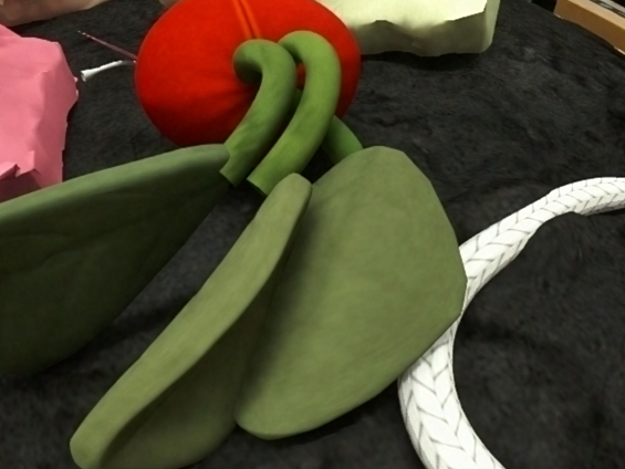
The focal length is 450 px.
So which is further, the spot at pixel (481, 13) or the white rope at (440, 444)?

the spot at pixel (481, 13)

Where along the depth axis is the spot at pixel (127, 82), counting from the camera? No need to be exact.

0.21 m

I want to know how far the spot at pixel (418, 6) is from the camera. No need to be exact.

0.20 m

